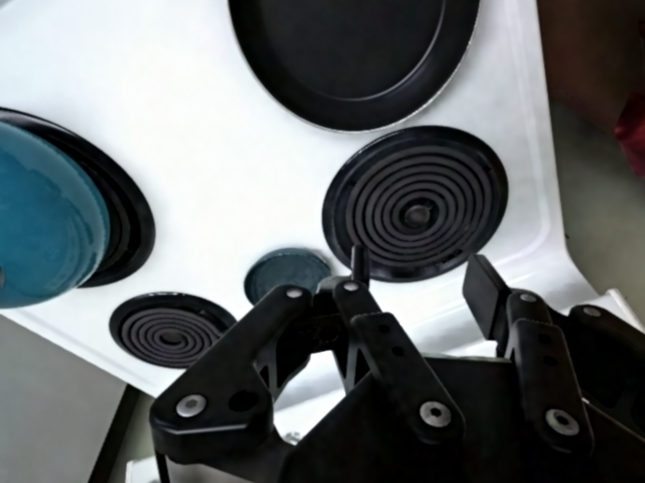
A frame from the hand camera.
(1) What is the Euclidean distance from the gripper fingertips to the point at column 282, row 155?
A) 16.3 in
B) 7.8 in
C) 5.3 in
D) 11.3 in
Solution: D
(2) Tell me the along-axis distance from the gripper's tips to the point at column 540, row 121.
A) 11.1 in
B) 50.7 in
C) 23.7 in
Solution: A
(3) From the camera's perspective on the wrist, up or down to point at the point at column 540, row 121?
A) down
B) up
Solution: B
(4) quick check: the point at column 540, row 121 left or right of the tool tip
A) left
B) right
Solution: B
